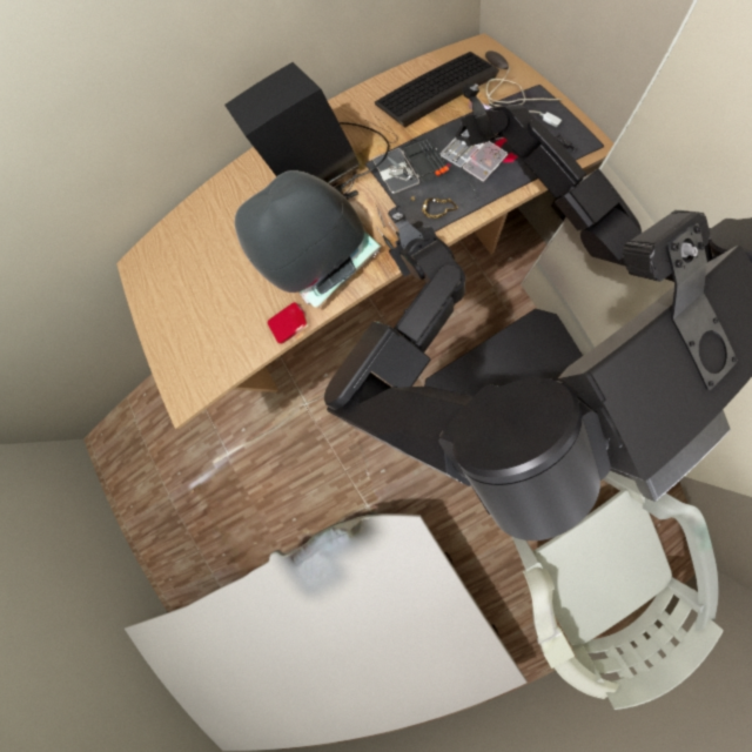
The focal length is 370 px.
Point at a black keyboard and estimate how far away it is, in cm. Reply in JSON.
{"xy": [421, 101], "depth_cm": 81.7}
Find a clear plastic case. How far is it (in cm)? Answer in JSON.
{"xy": [476, 162], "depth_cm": 79.2}
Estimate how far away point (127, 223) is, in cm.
89.8
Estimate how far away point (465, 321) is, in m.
1.55
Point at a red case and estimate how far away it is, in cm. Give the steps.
Position in the image: (284, 324)
Edge pixels: (272, 333), (304, 312)
Span in the image = sqrt((304 - 272)^2 + (333 - 312)^2) = 38 px
Physical span ≈ 8.9 cm
Depth = focal length * physical span / span in the image = 370 * 8.9 / 38 = 86.7 cm
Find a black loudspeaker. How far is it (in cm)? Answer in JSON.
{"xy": [287, 133], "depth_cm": 62.2}
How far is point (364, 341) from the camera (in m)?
0.63
